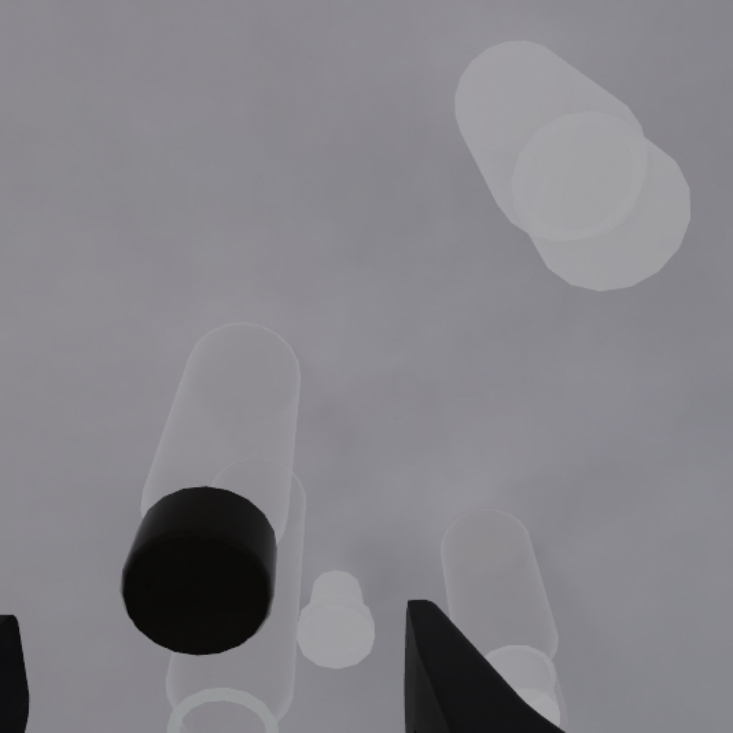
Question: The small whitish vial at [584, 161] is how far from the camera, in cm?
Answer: 10.8 centimeters.

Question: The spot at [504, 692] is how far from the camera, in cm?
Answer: 8.9 centimeters.

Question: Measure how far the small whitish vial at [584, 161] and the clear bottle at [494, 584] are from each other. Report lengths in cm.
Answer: 9.5 centimeters.

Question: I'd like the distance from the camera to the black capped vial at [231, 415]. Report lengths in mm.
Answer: 155 millimeters.

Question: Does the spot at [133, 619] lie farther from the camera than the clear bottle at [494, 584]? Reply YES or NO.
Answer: NO.

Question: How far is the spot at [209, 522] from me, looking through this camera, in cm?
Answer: 13.0 centimeters.

